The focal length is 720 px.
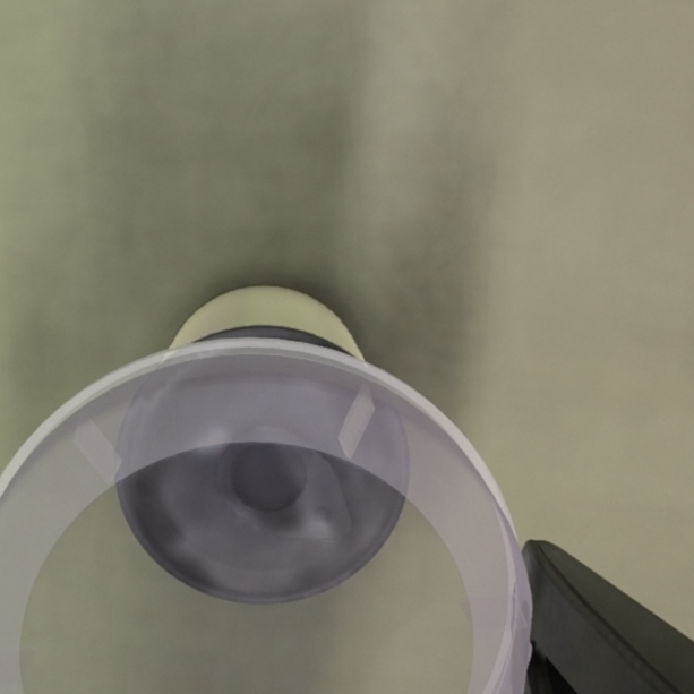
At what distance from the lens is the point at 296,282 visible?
19.4 cm

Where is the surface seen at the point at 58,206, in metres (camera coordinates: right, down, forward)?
(-0.076, -0.037, 0.182)

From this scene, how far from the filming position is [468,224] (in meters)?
0.196

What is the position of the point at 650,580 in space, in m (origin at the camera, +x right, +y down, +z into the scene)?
(0.089, 0.069, 0.227)

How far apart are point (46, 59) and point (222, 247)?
0.065 meters

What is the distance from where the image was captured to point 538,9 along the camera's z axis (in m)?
0.185

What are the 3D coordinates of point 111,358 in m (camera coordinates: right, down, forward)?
(-0.065, 0.003, 0.194)

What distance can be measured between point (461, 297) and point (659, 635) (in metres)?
0.132

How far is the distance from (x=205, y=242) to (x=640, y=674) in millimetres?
148

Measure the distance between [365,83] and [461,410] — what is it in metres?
0.093

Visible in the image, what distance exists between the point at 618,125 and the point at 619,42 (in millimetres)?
20

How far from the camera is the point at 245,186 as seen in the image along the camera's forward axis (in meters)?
0.187

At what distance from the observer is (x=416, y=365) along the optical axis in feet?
0.667

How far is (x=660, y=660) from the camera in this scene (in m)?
0.070

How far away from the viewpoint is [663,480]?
0.220 meters

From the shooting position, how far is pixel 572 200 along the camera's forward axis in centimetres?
19.7

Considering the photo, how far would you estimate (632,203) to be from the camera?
7.84 inches
